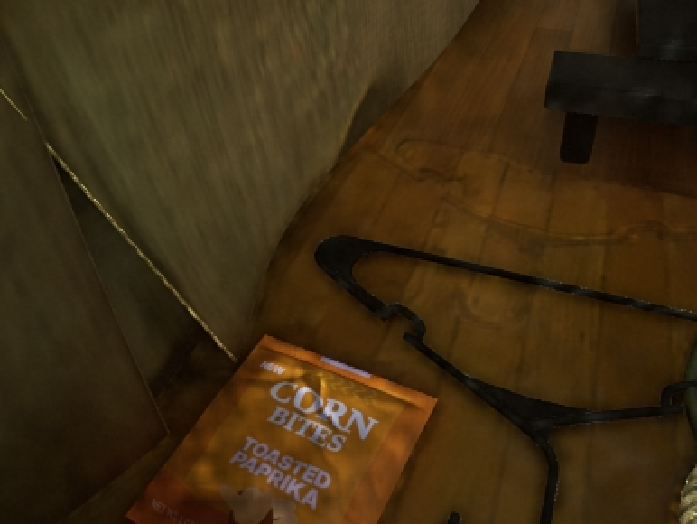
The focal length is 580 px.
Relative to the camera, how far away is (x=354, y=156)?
2.071ft

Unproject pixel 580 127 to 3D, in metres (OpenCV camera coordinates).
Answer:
(0.217, -0.126, 0.512)

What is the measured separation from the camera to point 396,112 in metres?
0.688

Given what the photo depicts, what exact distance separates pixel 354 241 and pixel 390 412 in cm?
18.2

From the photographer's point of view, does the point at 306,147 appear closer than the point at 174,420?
No

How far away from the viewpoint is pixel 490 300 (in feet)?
1.529

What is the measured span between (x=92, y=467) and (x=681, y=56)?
1.801 feet

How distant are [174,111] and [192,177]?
4.6 centimetres

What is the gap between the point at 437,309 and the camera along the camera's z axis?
1.530 ft

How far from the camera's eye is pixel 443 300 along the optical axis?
47.2 cm

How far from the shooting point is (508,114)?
2.174ft

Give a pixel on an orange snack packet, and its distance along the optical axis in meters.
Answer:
[333, 463], 0.359 meters

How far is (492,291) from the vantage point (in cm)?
47.3

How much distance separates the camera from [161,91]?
349 mm

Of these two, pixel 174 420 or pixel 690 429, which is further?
pixel 174 420

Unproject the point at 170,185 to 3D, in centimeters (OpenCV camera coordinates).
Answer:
(-10.7, -4.8, 37.0)

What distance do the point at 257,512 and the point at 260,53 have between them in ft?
1.016
